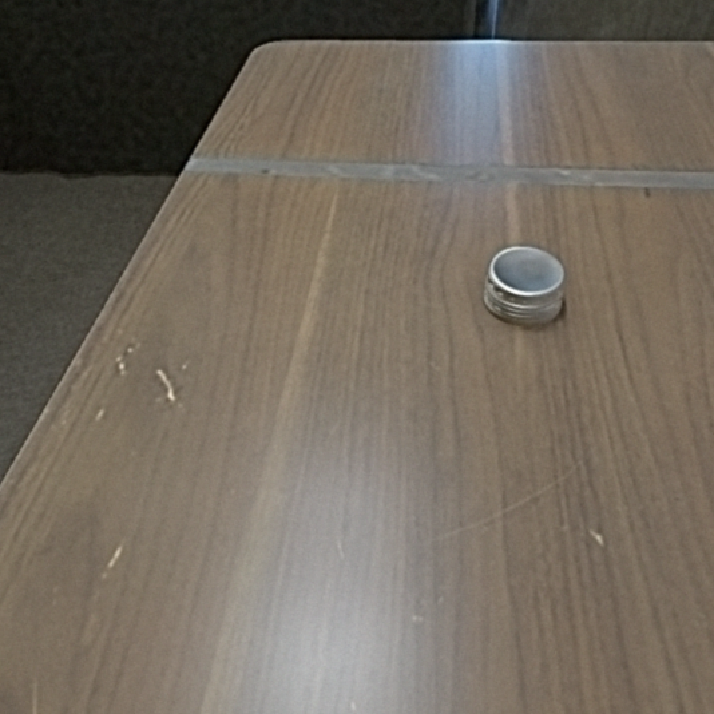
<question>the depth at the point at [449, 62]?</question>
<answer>~50.2 cm</answer>
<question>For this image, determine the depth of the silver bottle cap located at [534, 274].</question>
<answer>~29.0 cm</answer>
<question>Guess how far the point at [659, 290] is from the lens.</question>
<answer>~30.6 cm</answer>
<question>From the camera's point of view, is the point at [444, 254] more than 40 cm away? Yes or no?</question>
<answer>no</answer>
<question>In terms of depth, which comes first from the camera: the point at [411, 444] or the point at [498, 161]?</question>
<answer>the point at [411, 444]</answer>
